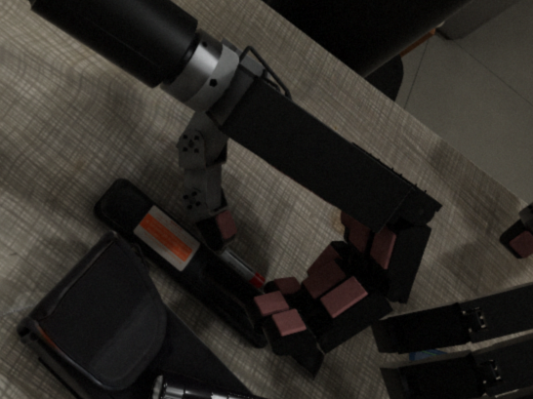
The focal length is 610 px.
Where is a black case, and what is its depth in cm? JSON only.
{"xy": [103, 307], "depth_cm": 40.4}
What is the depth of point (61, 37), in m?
0.54
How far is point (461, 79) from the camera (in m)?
1.98
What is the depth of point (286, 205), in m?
0.59
